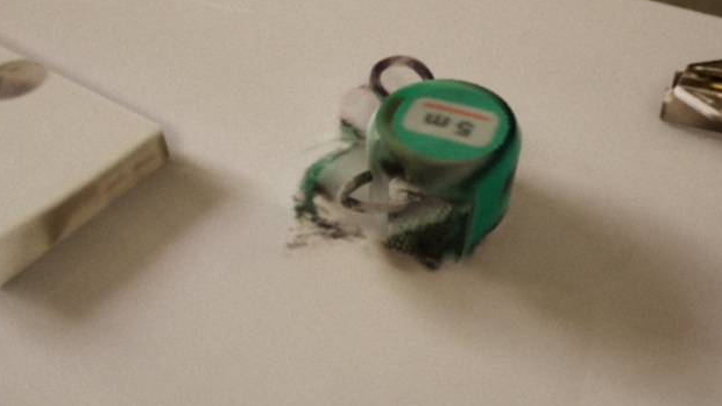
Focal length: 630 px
**width of the green tape measure at column 436, row 137? (in millimeters)**
58 mm

**depth of the flat white rectangular block at column 47, row 174
(in millimeters)**
258 mm

